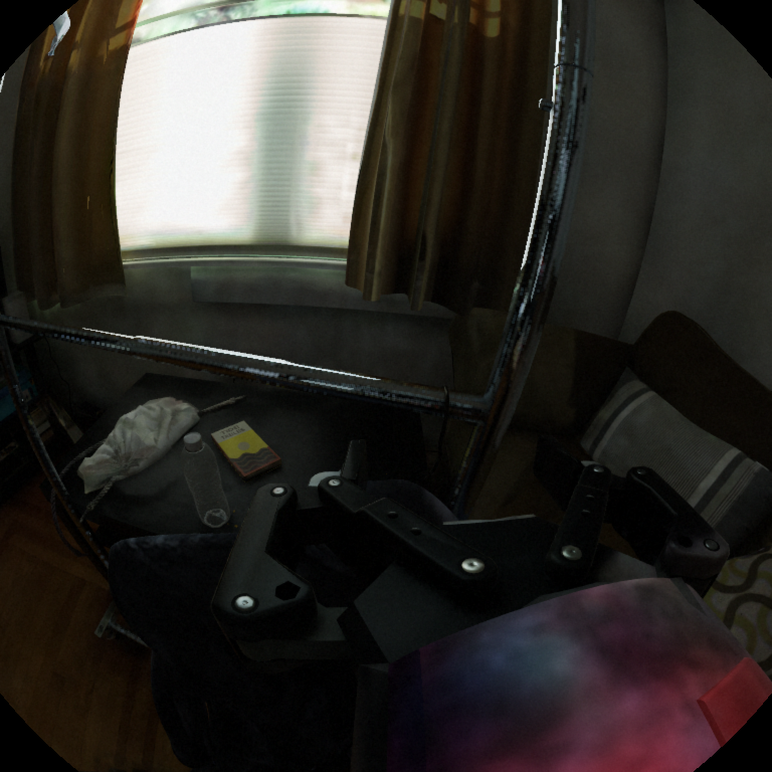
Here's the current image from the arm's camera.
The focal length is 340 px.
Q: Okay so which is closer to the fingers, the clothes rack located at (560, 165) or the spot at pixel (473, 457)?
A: The spot at pixel (473, 457).
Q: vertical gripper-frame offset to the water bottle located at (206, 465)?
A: Down by 16.8 cm.
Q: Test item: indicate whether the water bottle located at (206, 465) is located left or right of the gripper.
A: Left.
